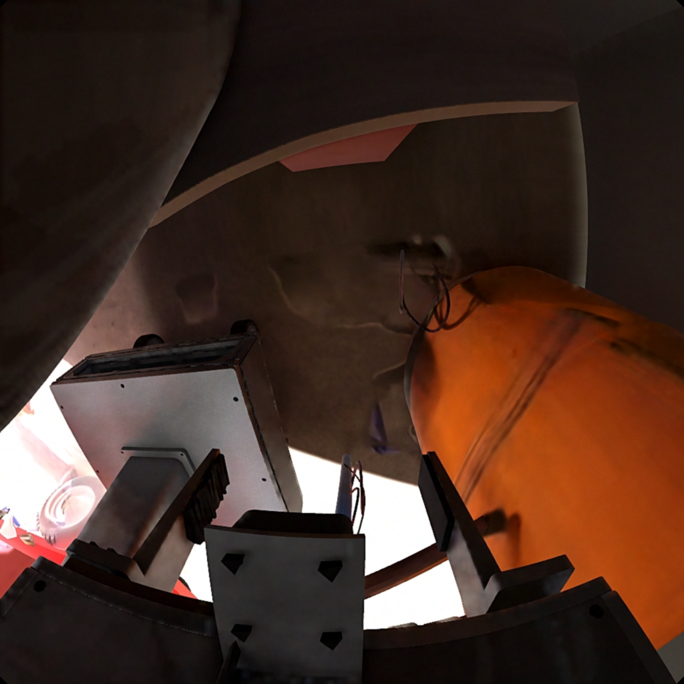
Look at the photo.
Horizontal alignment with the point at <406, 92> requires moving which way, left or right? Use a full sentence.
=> Horizontally, the point at <406, 92> is offset from the gripper to the right.
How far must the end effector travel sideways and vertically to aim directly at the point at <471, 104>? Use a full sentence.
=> To point right at the point at <471, 104>, I need to shift 84 mm to the right and 195 mm up.
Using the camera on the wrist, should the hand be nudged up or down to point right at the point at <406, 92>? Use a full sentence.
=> In the gripper's camera frame, the direction toward the point at <406, 92> is up.
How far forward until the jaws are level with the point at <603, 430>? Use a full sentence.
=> Ignoring sideways offset, the point at <603, 430> is ahead of the fingertips along the gripper's axis by 97 mm.
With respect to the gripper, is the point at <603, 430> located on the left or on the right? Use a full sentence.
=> Relative to my fingers, the point at <603, 430> is on my right.
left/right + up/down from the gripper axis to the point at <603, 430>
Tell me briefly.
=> It's 281 mm to the right and 53 mm down.
